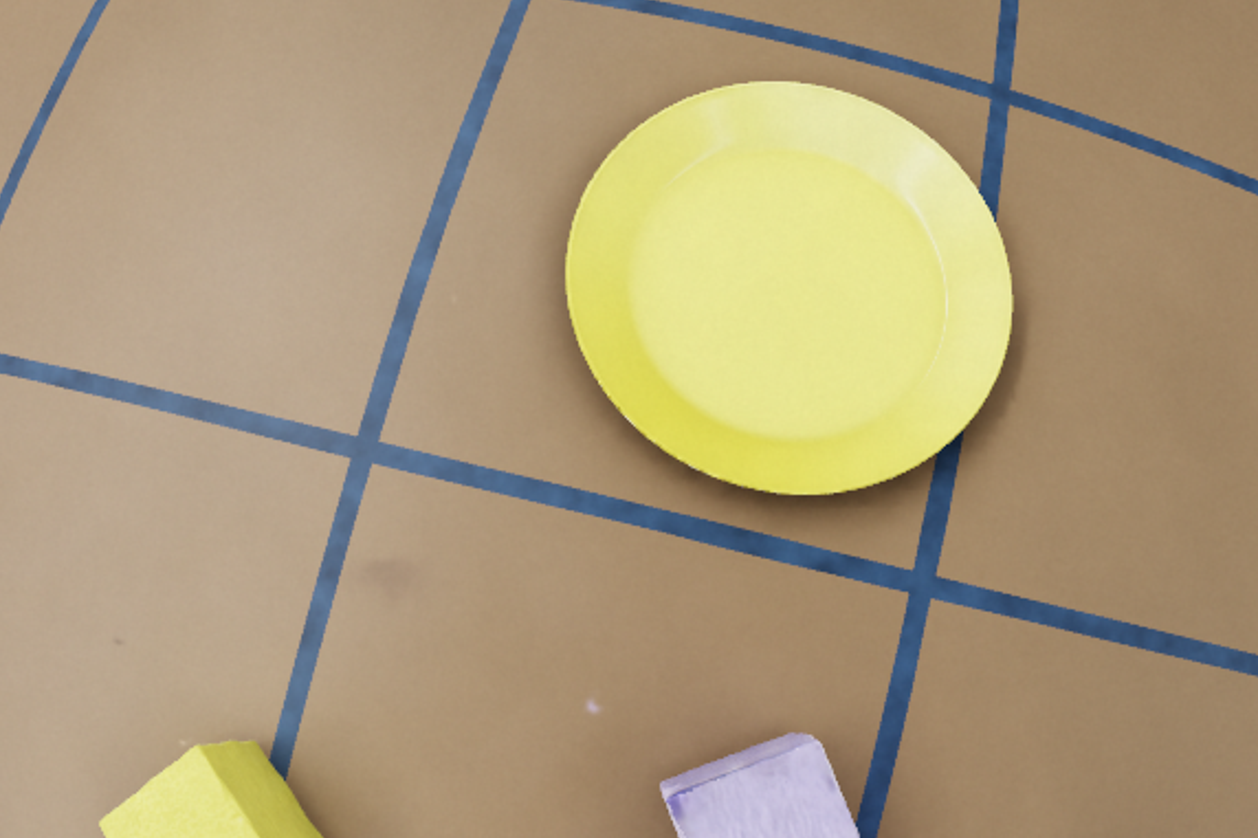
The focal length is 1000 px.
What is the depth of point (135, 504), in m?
0.40
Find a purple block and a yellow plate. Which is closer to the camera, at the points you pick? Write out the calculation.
Purple block: at (755, 836), depth ≈ 31.9 cm
Yellow plate: at (781, 254), depth ≈ 41.4 cm
Comparison: 31.9 < 41.4
Closer to the camera: purple block
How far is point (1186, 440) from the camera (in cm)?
40.5
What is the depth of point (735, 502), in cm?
40.0
